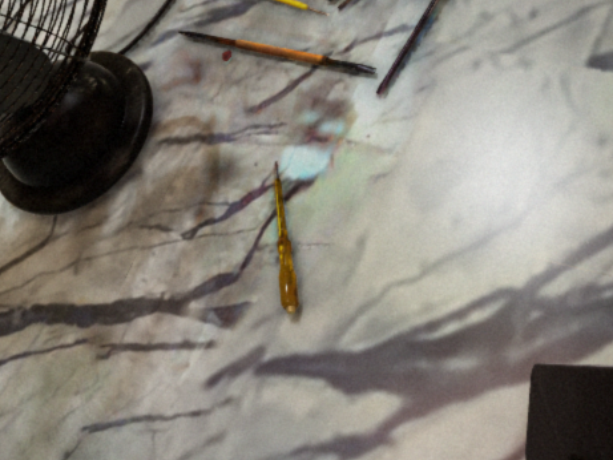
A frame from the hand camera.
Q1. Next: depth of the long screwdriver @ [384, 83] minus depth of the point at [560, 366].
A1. 69.6 cm

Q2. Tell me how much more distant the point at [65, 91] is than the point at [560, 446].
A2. 69.7 cm

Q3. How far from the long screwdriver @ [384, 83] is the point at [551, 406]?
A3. 71.7 cm

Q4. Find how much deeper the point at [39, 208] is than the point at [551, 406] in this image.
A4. 79.1 cm

